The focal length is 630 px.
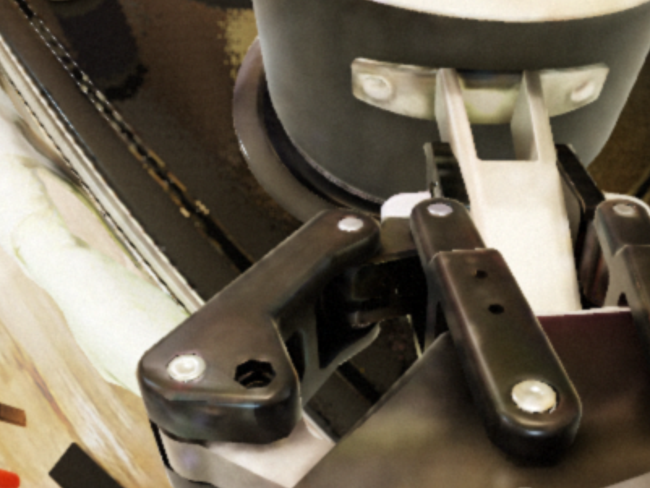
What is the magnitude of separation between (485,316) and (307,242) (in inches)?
1.55

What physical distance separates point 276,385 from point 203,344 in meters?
0.014

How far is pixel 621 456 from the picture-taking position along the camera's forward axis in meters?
0.072

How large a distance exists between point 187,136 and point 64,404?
104.6 centimetres

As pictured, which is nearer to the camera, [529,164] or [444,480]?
[444,480]

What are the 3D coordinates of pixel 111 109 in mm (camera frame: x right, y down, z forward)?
(-116, -70, 322)

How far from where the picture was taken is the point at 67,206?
4.486ft

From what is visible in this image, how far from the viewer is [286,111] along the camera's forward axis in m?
0.254

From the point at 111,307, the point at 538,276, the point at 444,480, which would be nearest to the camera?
the point at 444,480

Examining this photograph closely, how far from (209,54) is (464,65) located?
198 mm

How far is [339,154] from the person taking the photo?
0.790 feet

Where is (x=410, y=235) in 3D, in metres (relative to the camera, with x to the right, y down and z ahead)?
(0.018, -0.002, 0.128)

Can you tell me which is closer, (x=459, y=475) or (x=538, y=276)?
(x=459, y=475)

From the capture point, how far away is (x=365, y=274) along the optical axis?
0.121m

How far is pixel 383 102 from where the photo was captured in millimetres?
194

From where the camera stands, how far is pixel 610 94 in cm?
20.3

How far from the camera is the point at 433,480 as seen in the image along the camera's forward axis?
2.83 inches

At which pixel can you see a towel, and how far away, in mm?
(8,196), 368 mm
